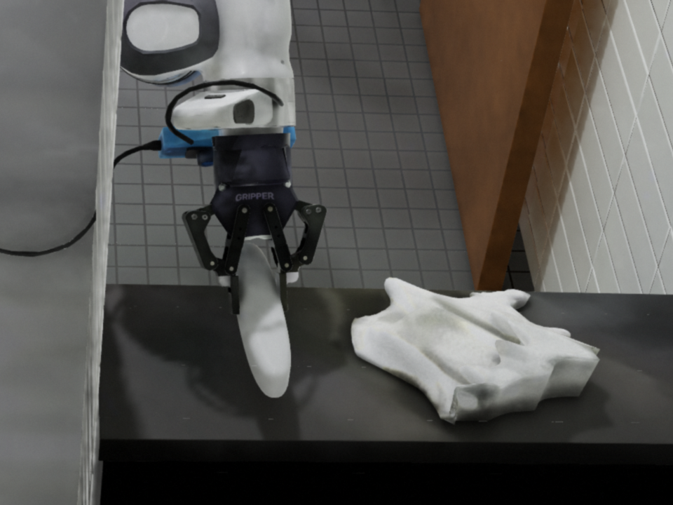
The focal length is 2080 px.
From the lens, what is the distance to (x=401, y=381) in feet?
6.704

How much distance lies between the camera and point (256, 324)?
1973 millimetres

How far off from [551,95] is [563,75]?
0.081m

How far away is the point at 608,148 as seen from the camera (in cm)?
307.1

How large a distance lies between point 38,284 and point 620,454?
607 mm

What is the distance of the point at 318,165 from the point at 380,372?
162.8 cm

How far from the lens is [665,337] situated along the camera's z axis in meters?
2.134

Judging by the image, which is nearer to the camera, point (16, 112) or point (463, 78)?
point (16, 112)

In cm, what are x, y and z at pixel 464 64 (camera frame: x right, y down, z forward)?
(22.1, -32.5, 358.3)

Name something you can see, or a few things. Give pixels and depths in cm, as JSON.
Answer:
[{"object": "door", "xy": [502, 153], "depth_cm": 328.7}, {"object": "white cloth", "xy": [414, 323], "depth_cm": 204.7}, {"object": "elongated white bar", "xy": [255, 277], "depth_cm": 201.6}]

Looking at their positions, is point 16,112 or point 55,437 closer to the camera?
point 16,112

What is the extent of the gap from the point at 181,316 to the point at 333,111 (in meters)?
1.731

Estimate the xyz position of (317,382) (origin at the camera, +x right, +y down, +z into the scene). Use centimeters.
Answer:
(-1.8, 12.7, 202.9)

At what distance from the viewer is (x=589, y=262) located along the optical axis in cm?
316.1

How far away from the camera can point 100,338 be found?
185.6 cm

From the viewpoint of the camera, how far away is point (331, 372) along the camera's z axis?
2.040 metres

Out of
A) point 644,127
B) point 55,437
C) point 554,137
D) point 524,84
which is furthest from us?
point 554,137

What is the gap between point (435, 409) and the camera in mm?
2023
